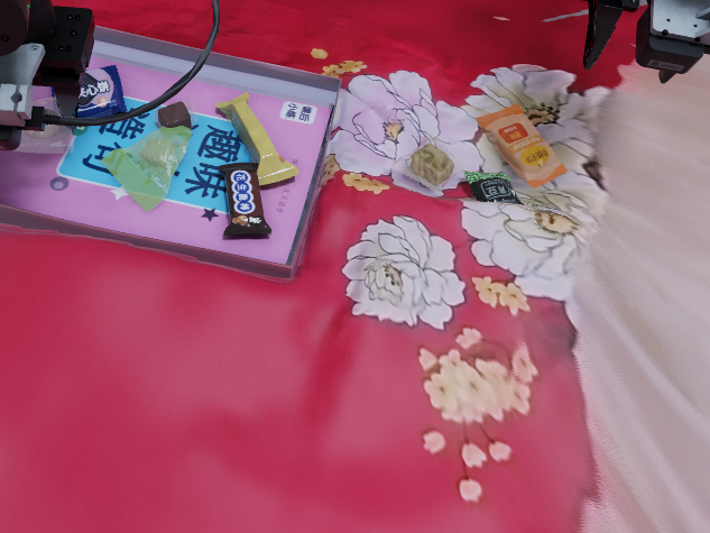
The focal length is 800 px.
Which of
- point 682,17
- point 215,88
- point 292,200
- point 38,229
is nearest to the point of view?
point 682,17

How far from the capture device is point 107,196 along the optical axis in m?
0.731

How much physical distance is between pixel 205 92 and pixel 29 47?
23.4 cm

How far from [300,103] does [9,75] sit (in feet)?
1.003

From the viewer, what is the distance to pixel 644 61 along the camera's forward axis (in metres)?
0.572

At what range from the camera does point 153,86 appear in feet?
2.655

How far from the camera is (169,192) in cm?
74.1

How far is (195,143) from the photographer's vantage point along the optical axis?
0.777 metres

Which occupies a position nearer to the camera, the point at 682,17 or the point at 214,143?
the point at 682,17

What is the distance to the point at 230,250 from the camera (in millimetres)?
713

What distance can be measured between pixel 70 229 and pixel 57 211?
0.115ft

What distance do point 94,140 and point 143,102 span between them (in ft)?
0.214

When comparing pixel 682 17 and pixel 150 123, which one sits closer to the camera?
pixel 682 17

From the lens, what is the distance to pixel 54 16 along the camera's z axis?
617 mm

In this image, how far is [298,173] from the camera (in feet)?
2.464

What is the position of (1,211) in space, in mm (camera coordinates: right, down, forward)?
(-301, -47, 690)

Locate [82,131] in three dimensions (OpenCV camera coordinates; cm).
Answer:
(-25.9, -12.8, 76.8)

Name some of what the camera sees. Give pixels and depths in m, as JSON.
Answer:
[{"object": "black green pea packet", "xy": [481, 186], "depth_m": 0.763}, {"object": "green milk snack pack", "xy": [145, 158], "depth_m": 0.743}, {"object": "orange rice cracker pack", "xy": [522, 157], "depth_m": 0.784}, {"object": "square wrapped snack", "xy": [433, 161], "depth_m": 0.763}, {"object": "yellow wrapped bar", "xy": [241, 116], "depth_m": 0.765}, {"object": "brown chocolate bar", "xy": [240, 208], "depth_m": 0.719}]
